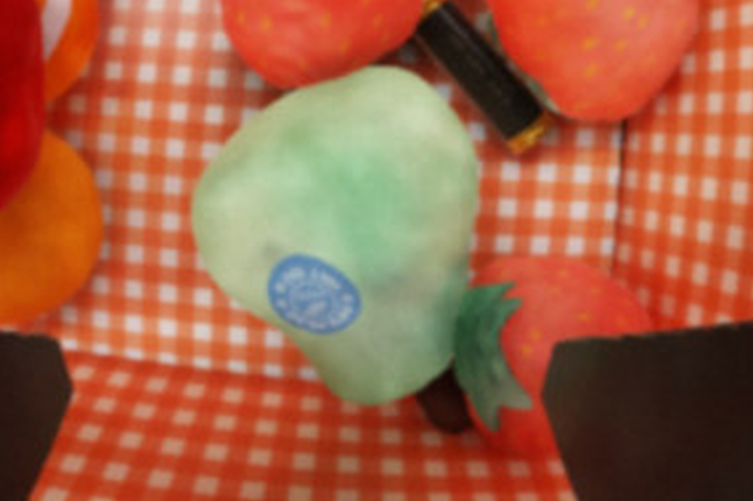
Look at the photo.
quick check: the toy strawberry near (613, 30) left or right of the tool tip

right

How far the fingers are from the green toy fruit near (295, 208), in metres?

0.041 metres

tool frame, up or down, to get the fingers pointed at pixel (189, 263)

down

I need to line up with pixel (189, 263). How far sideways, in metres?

left: 0.037 metres

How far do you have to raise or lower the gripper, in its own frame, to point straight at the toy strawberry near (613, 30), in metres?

up: 0.035 metres

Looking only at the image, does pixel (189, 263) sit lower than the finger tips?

no

